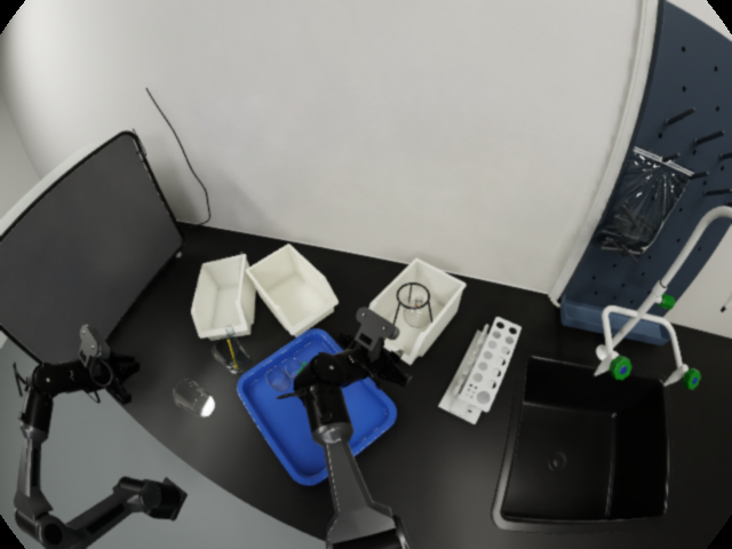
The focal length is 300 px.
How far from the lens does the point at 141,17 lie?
0.523m

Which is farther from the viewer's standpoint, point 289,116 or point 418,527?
point 289,116

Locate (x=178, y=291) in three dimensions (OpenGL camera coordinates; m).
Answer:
(-0.685, -0.061, -0.958)

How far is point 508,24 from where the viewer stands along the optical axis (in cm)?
38.6

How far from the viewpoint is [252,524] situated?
3.183 feet

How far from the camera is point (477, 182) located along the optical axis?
0.673m

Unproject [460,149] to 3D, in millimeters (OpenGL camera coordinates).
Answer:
(217, 287, -628)

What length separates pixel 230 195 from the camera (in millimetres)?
1017

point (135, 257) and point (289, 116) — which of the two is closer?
point (289, 116)

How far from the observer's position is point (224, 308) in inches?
34.85

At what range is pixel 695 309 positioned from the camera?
22.98 inches

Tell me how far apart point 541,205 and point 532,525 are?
0.744 m

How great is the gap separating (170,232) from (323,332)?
0.759 m

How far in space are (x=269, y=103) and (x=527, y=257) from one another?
833 millimetres

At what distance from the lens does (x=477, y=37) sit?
0.430 metres

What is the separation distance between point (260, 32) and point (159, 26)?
42.2 centimetres

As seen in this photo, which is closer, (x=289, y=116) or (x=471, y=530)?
(x=471, y=530)
